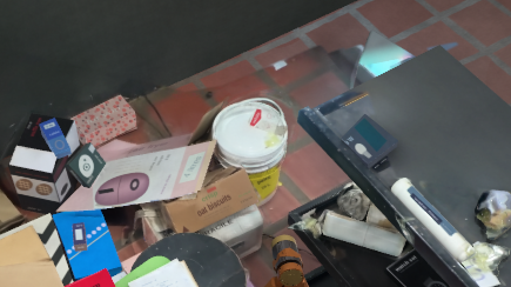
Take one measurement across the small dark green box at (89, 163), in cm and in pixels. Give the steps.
Actual span ≈ 13.4 cm
Endpoints: (75, 178), (99, 154)
Apparent span = √((99 − 75)² + (178 − 154)²) = 34 px
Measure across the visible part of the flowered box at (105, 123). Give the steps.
Actual span ≈ 14.7 cm
Endpoints: (97, 105), (112, 137)
Apparent span = √((112 − 97)² + (137 − 105)²) = 35 px
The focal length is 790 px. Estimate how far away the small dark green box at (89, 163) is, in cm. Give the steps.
Depth = focal length × actual span ÷ apparent span = 790 × 13.4 ÷ 34 = 311.4 cm
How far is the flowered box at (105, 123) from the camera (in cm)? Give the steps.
Depth = focal length × actual span ÷ apparent span = 790 × 14.7 ÷ 35 = 331.8 cm
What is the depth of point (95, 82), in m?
3.282
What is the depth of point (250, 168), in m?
2.942
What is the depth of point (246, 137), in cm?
295.2
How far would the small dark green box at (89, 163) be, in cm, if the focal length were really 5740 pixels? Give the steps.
Depth = focal length × actual span ÷ apparent span = 5740 × 13.4 ÷ 34 = 2262.2 cm
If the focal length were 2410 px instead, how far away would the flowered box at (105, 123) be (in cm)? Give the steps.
Depth = focal length × actual span ÷ apparent span = 2410 × 14.7 ÷ 35 = 1012.2 cm
